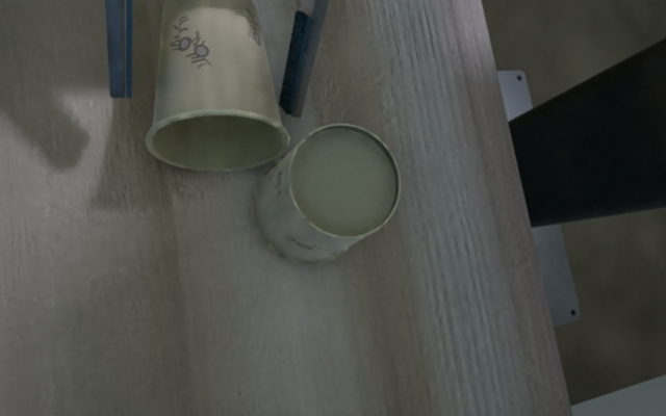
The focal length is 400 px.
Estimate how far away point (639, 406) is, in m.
1.070
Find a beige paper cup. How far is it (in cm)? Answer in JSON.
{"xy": [206, 79], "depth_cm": 18.7}
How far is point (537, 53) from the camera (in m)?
1.304
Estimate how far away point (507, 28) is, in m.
1.287
